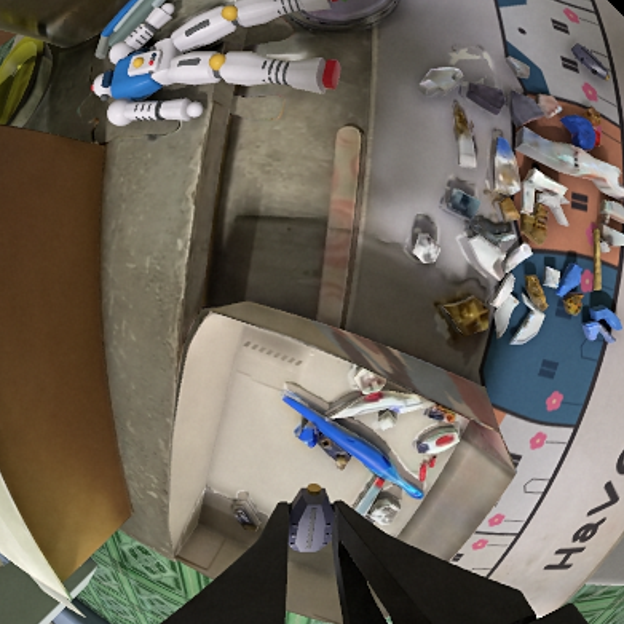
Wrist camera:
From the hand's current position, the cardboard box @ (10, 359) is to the left.
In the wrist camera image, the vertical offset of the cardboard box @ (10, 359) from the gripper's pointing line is 4.5 centimetres up.
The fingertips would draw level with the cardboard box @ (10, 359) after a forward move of 4.0 centimetres.
